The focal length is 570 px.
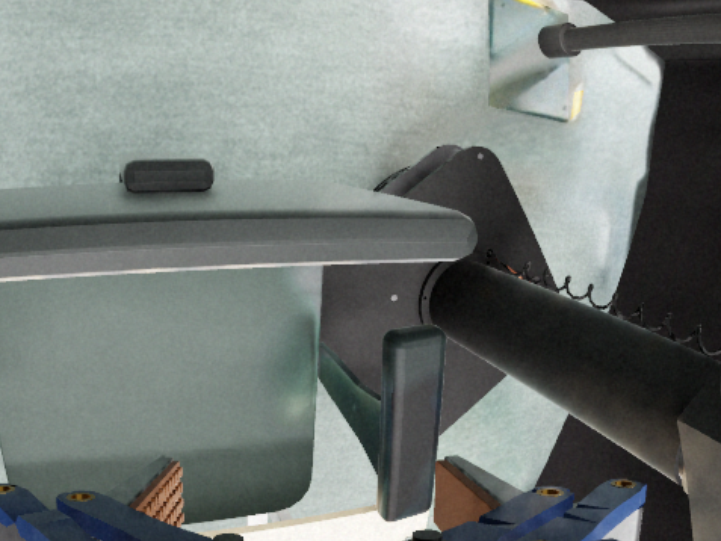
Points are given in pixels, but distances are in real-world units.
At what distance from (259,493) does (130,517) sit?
844 mm

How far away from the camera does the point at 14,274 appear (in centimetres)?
29.7

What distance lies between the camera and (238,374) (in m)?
0.797

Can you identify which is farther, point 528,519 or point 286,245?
point 286,245

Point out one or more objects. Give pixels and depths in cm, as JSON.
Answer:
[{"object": "office chair", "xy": [194, 377], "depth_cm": 77.0}]

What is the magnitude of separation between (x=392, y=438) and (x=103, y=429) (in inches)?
16.36

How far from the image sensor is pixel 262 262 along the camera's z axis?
0.364 metres

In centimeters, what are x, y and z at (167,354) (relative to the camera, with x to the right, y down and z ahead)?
(-26.7, 11.5, 74.6)

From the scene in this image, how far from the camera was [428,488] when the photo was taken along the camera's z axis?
0.676 metres

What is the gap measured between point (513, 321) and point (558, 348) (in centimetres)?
11.0

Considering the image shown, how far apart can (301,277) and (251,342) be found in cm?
11.8

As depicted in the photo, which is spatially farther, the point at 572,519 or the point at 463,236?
the point at 463,236

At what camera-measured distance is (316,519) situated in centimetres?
74.0

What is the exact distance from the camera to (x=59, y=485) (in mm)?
714

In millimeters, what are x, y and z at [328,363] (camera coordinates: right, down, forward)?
(-46, 137, 827)

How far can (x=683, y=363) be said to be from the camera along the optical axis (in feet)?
2.004

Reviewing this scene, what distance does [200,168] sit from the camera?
464mm

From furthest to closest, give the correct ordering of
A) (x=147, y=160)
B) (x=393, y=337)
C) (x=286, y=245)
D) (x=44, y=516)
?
(x=393, y=337), (x=147, y=160), (x=286, y=245), (x=44, y=516)
